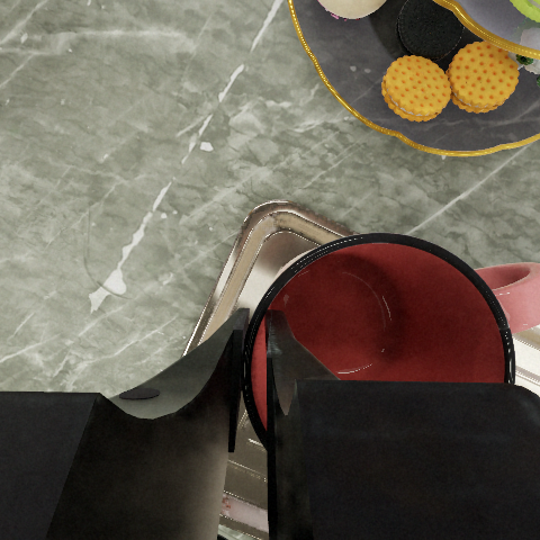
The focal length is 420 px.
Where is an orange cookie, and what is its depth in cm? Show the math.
Position in the image: (417, 86)
Endpoints: (387, 69), (444, 107)
Size in the image = √((444 - 387)² + (107 - 69)²) = 69 px
True size ≈ 4.7 cm
Depth = focal length × true size / size in the image = 420 × 4.7 / 69 = 28.6 cm
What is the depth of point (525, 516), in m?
0.030
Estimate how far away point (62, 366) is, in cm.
32.1
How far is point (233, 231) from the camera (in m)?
0.316
